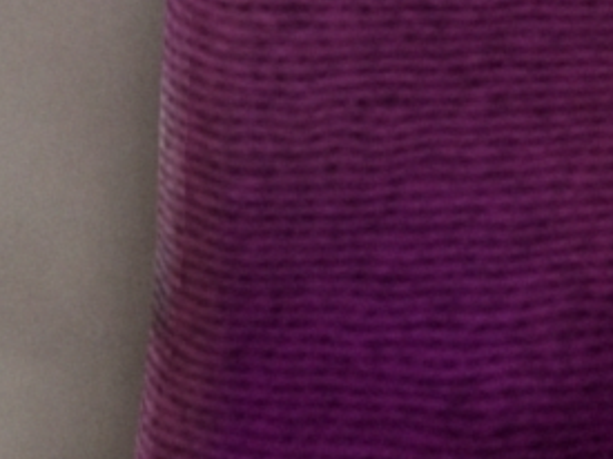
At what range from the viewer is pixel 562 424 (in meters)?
0.124

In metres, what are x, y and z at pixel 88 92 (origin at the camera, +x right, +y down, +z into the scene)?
(-0.026, -0.017, 0.147)

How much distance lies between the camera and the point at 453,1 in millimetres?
115

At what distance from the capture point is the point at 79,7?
5.74 inches

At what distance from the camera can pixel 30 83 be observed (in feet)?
0.485

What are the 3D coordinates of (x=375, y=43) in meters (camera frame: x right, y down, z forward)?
(0.007, -0.018, 0.117)

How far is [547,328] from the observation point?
122 mm

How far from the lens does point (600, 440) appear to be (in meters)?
0.124

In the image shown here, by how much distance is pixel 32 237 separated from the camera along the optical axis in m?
0.152

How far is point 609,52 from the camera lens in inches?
4.58
